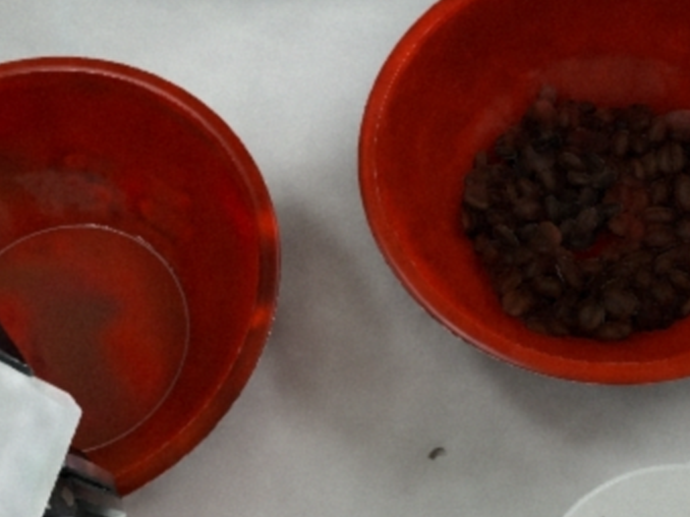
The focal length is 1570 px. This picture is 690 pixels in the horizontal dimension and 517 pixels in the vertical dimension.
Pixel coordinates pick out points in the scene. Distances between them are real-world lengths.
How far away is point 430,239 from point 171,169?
92mm

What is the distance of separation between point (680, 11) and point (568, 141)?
0.193ft

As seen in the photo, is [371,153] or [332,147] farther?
[332,147]

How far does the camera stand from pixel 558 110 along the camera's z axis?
0.57 metres

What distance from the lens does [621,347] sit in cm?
53.1

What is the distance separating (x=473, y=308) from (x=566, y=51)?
0.347ft

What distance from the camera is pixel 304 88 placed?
0.60 meters

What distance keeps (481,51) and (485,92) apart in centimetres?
1.6

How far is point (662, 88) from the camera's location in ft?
1.87

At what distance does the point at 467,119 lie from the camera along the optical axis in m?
0.57

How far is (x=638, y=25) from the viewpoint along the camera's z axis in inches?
22.11

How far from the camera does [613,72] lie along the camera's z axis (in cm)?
57.2

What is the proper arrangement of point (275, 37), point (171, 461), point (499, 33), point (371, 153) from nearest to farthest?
1. point (171, 461)
2. point (371, 153)
3. point (499, 33)
4. point (275, 37)

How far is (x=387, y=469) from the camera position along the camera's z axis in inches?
20.88

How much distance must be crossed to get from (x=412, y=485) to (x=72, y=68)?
0.18 meters

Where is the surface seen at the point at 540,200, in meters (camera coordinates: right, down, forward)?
(0.069, -0.020, 0.559)

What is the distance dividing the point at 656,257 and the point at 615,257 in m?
0.01

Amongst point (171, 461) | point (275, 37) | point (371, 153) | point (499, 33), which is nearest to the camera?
point (171, 461)

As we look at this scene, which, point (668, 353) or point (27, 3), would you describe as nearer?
point (668, 353)

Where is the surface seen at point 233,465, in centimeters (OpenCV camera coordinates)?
(-3.8, 7.1, 53.6)

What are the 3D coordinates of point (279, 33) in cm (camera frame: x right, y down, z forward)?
(-2.5, -8.8, 61.3)

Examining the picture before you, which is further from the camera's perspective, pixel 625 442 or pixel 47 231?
pixel 47 231

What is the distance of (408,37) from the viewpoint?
1.762ft
